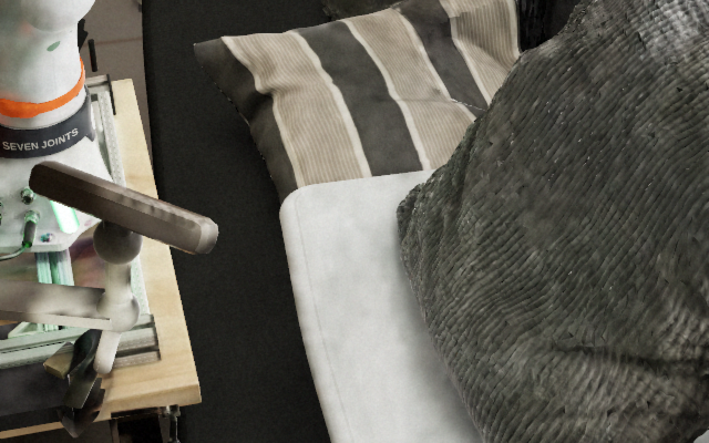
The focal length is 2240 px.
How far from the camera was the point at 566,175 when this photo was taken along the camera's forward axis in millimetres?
2472

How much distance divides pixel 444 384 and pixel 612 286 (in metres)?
0.291

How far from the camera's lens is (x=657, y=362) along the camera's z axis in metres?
2.331

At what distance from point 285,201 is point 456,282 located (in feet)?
1.229

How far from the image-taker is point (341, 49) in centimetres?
306.2

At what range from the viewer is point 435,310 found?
99.99 inches

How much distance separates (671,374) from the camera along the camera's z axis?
232.6cm

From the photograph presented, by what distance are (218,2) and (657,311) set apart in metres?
1.356

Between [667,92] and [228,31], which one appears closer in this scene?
[667,92]

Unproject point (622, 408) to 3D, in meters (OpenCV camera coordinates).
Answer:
(0.280, 0.195, 2.339)

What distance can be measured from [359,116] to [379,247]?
0.861ft

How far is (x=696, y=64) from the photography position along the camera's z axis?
7.844ft

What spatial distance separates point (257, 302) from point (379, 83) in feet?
1.137

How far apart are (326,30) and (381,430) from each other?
80.5cm

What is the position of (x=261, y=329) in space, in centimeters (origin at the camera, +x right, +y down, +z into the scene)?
(-11.9, 13.9, 287.3)

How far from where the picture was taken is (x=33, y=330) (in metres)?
2.393

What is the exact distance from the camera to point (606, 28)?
252.8 centimetres

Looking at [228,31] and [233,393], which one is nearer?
[233,393]

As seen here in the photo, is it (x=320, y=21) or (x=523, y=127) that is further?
(x=320, y=21)

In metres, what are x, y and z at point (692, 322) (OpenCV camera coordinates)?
(0.349, 0.105, 2.307)

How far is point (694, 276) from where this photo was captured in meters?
2.294

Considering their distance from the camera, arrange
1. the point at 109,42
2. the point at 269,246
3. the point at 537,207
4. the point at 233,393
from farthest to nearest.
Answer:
the point at 109,42
the point at 269,246
the point at 233,393
the point at 537,207

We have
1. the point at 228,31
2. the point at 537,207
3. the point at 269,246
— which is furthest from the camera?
the point at 228,31
